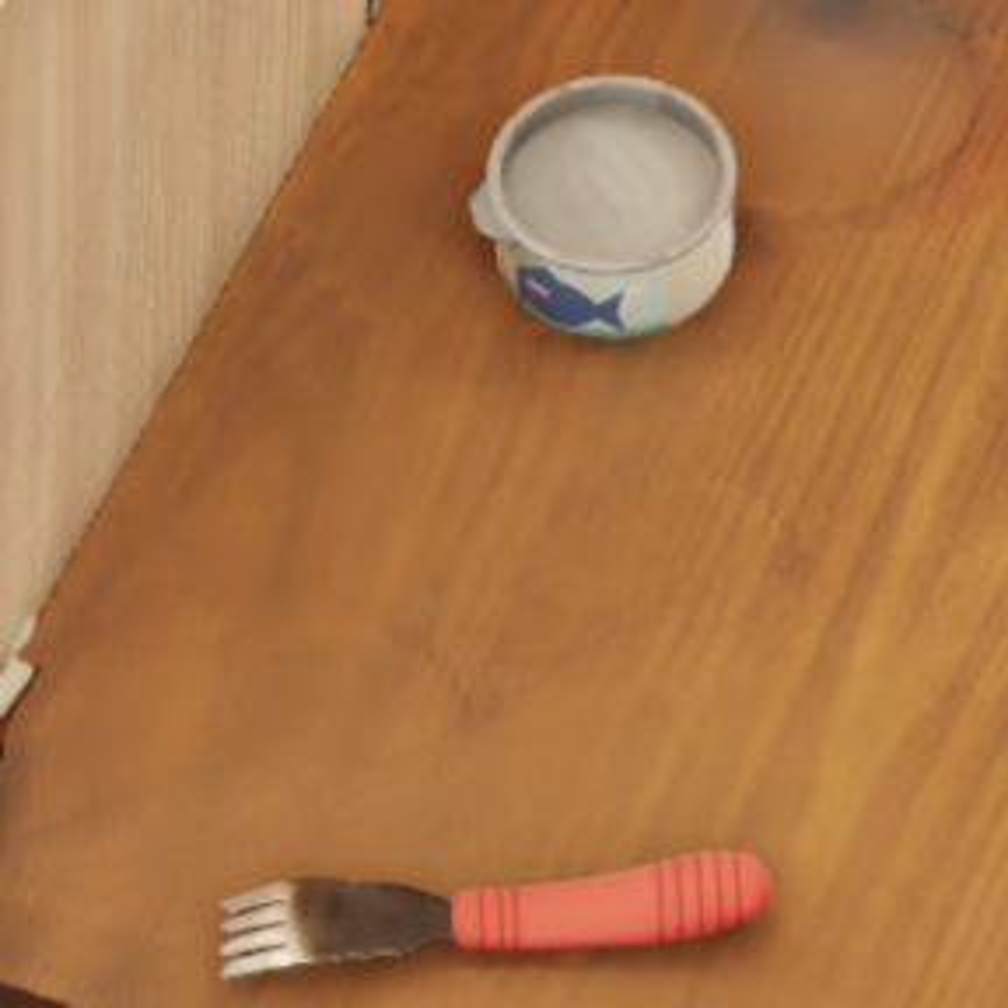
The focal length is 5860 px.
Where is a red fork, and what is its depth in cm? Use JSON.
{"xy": [694, 901], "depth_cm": 146.1}
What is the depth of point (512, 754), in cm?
150.4
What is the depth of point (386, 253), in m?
1.597
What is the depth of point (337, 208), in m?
1.606
